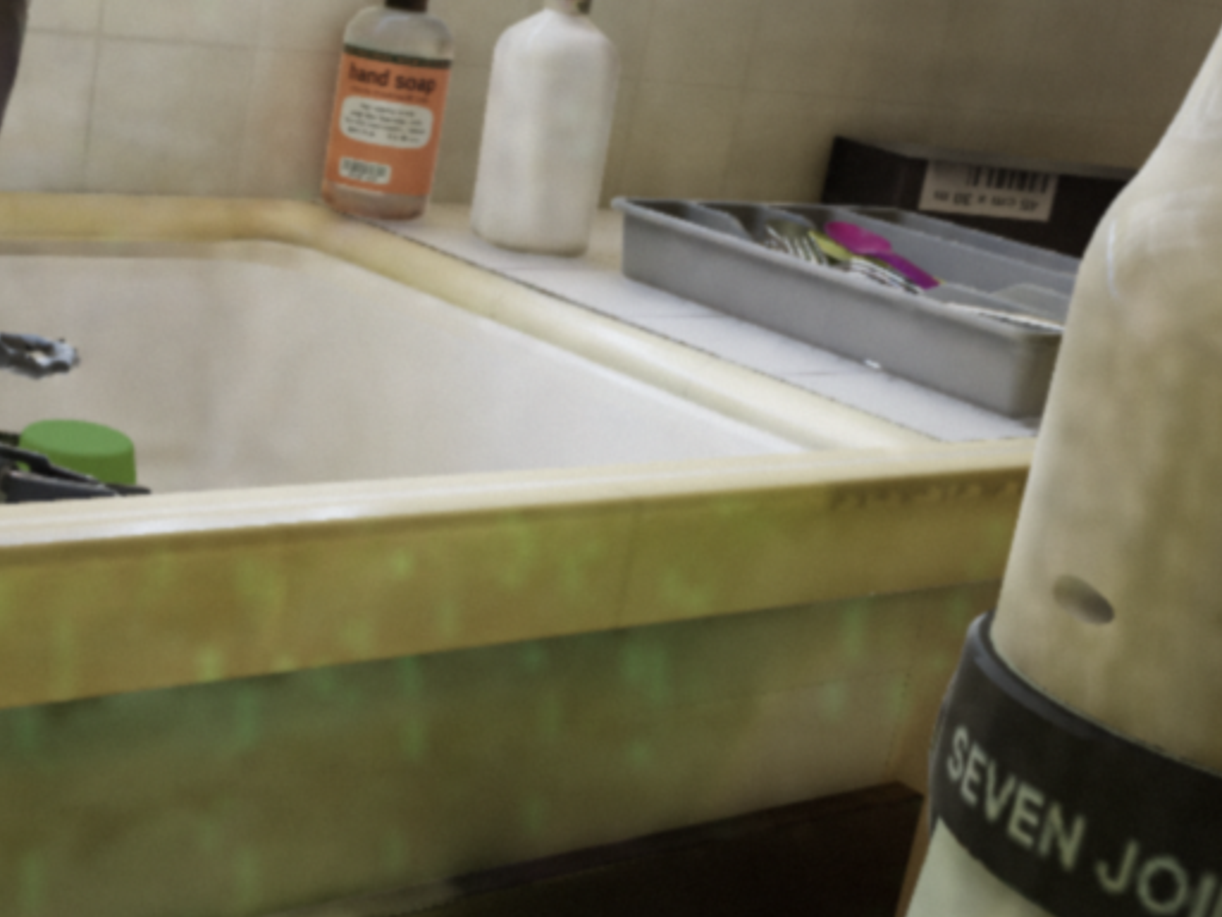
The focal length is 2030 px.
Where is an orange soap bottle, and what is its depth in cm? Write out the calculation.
Location: (387, 177)
Edge pixels: (371, 216), (404, 12)
Size in pixels = sqrt((404 - 371)^2 + (216 - 12)^2) = 207 px
Real size ≈ 12.5 cm
Distance from the camera = focal length * real size / size in pixels = 2030 * 12.5 / 207 = 122.6 cm
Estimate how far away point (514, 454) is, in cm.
108.9
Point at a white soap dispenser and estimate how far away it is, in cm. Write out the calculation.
Location: (554, 84)
Edge pixels: (526, 252), (565, 12)
Size in pixels = sqrt((565 - 526)^2 + (252 - 12)^2) = 243 px
Real size ≈ 14.3 cm
Distance from the camera = focal length * real size / size in pixels = 2030 * 14.3 / 243 = 119.5 cm
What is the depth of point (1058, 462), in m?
0.371
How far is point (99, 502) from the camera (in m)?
0.650
